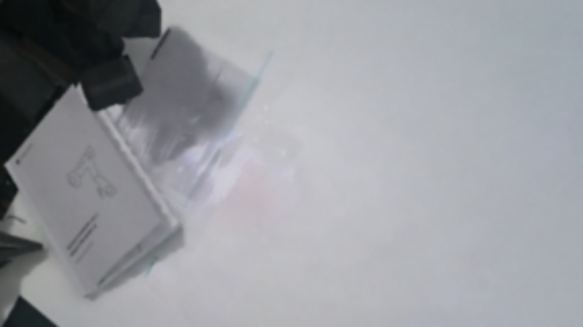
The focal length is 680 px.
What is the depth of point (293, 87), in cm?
81.5
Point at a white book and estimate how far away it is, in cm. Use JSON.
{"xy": [103, 226], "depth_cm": 81.2}
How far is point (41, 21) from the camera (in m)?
1.165
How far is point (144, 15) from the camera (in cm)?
75.7
